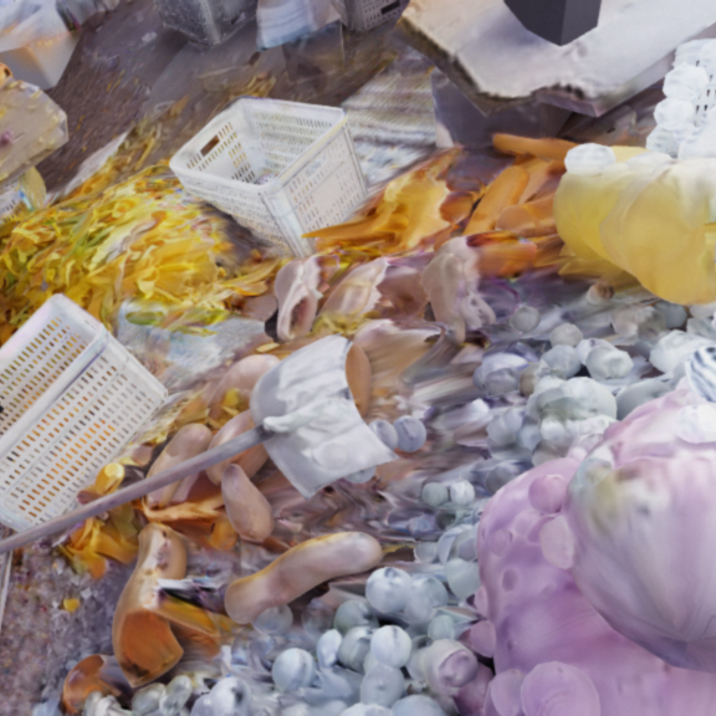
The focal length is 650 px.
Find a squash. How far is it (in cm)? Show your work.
Pixel: (343, 556)
Endpoints: (225, 605), (374, 538)
Apparent size = sqrt((374 - 225)**2 + (605 - 538)**2) = 163 px
True size ~ 33.8 cm
Depth = focal length * true size / apparent size = 650 * 33.8 / 163 = 134.8 cm
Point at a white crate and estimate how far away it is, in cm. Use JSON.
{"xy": [137, 379], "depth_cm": 164.0}
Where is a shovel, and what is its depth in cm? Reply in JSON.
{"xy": [322, 400], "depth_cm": 139.9}
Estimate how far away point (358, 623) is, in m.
1.256
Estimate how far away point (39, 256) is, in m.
2.187
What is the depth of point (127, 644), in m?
1.348
